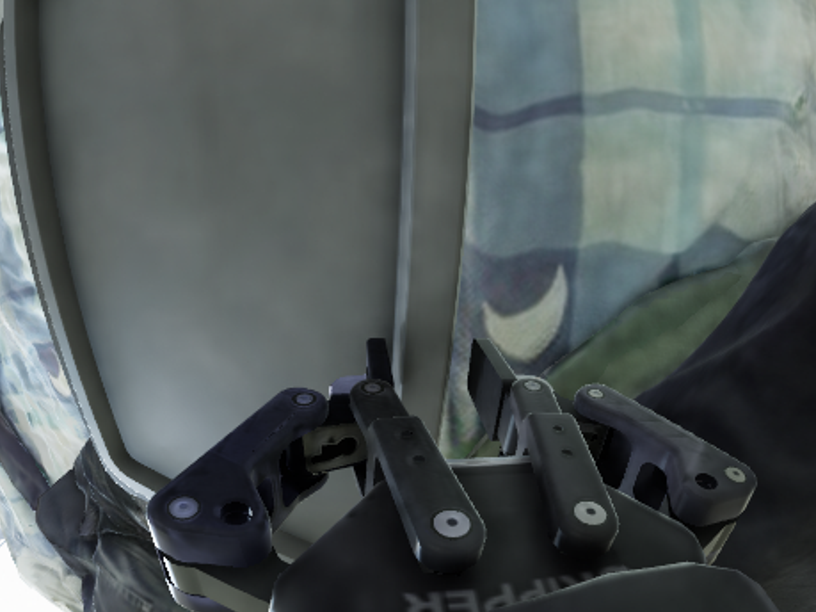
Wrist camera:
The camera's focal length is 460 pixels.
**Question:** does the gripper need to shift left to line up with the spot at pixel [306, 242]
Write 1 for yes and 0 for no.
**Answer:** 1

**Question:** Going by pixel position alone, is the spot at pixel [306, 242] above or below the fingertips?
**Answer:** above

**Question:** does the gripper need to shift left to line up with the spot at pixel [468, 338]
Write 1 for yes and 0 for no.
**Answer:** 0

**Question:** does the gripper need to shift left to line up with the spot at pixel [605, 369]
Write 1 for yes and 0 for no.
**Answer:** 0

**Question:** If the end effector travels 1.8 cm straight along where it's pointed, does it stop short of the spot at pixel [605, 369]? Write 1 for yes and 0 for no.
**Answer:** 1

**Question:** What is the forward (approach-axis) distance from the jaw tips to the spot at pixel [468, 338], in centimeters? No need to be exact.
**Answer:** approx. 9 cm

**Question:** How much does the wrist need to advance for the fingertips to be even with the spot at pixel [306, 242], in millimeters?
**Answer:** approx. 17 mm

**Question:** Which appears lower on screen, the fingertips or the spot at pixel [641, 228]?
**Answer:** the fingertips

